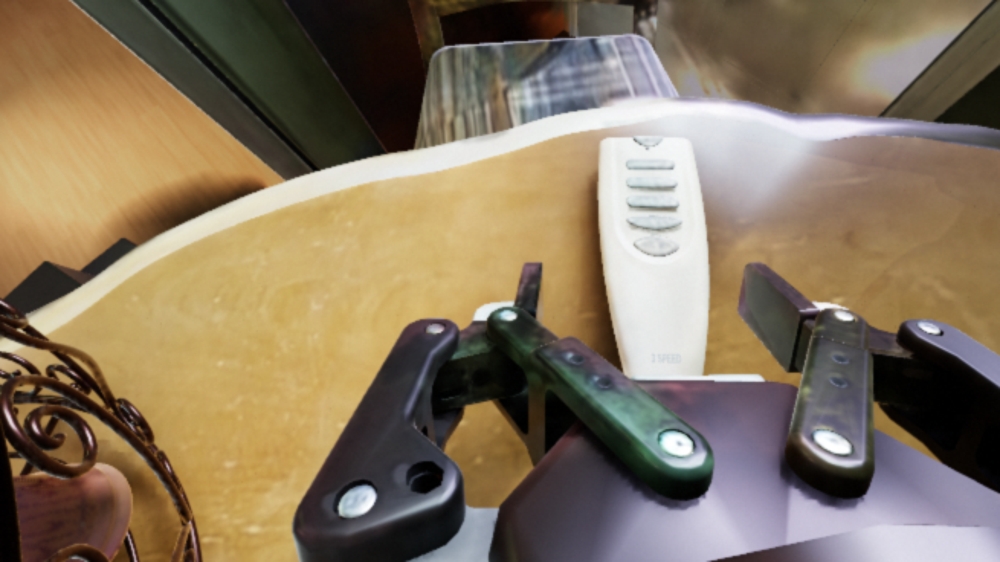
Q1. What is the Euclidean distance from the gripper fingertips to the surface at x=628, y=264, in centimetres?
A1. 2

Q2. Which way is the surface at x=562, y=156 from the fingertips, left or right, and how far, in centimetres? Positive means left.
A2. 3

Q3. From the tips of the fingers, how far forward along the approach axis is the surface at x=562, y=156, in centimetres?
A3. 9

